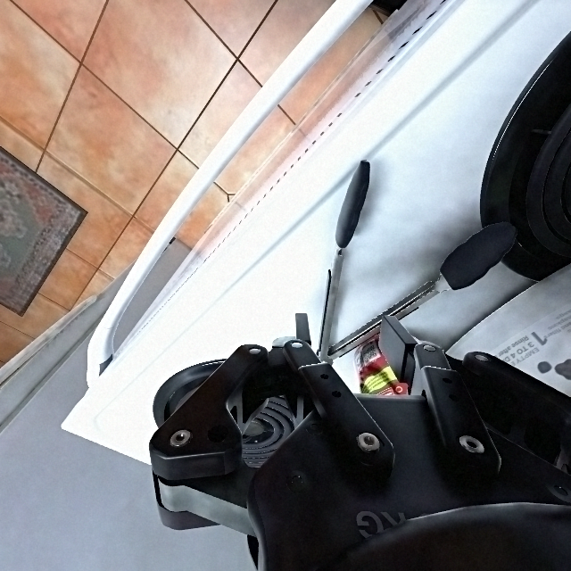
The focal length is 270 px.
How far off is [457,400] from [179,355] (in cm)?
25.8

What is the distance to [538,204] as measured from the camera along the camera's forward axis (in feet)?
0.578

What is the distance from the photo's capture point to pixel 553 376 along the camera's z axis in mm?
166

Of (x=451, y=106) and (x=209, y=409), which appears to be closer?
(x=209, y=409)

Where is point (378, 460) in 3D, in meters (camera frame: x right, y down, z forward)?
(0.021, 0.040, 0.063)

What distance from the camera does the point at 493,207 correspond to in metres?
0.187

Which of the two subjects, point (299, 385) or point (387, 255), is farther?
point (387, 255)

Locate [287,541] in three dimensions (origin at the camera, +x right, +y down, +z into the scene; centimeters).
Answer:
(0.0, 4.9, 5.2)

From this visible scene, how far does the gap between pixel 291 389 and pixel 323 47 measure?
9.13 inches

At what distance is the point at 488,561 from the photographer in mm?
30

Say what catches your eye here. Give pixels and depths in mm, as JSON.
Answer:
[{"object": "refrigerator door", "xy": [12, 391], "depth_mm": 515}]

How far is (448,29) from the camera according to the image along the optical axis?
0.139 m

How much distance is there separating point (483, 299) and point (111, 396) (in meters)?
0.394

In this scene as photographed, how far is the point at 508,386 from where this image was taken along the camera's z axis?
0.329ft

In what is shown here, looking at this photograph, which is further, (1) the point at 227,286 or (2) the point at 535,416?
(1) the point at 227,286

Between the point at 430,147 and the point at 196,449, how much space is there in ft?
0.657

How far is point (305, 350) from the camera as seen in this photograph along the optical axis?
0.116 meters

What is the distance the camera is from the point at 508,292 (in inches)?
8.98
